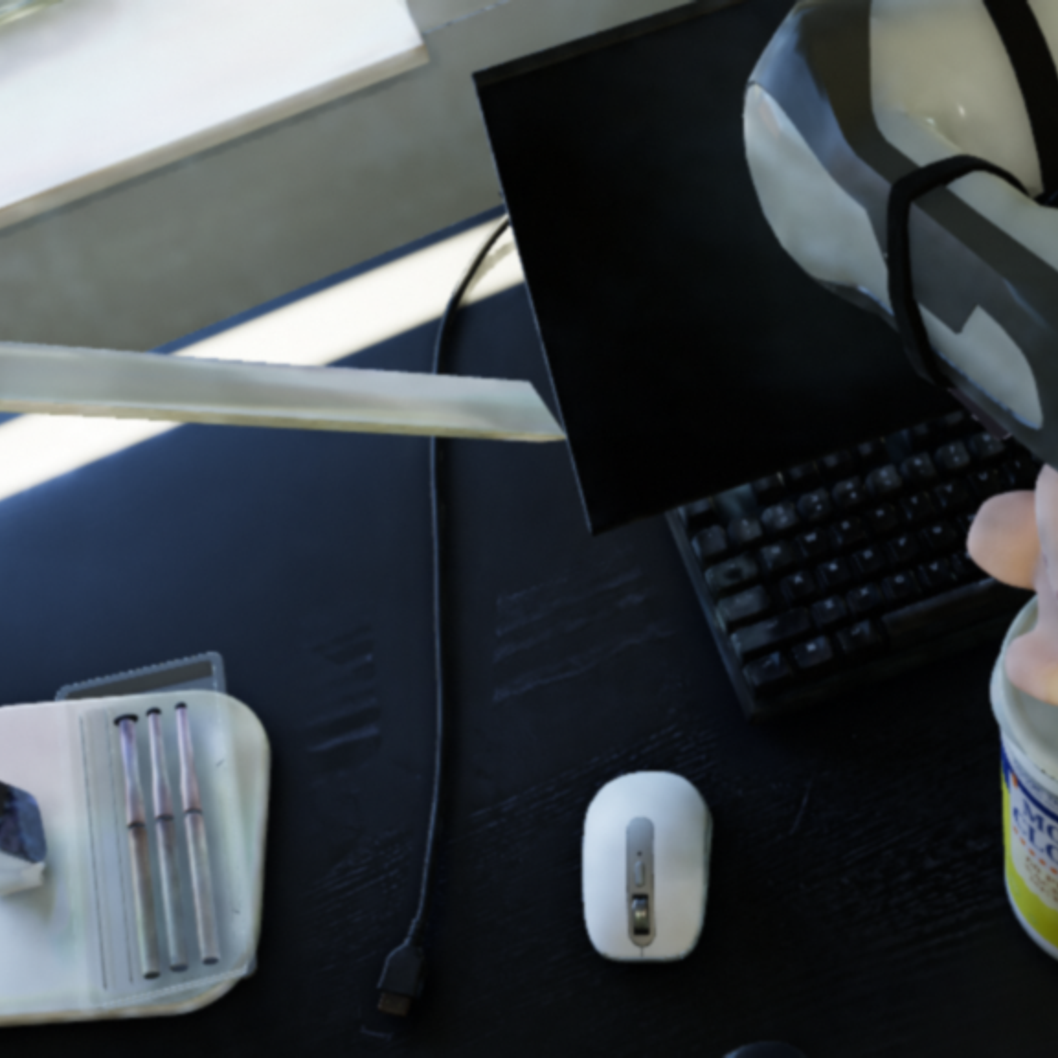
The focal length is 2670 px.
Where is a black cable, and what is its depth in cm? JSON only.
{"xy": [395, 998], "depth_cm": 127.6}
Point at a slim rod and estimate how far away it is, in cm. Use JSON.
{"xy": [195, 809], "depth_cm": 132.7}
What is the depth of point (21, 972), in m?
1.302
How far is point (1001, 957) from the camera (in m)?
1.265
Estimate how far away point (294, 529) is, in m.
1.434
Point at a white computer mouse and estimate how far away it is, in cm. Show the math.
Location: (654, 814)
Edge pixels: (638, 960), (652, 771)
Size in the image = sqrt((652 - 638)**2 + (960 - 771)**2) = 190 px
True size ~ 9.4 cm
Depth = focal length * true size / size in the image = 2670 * 9.4 / 190 = 132.1 cm
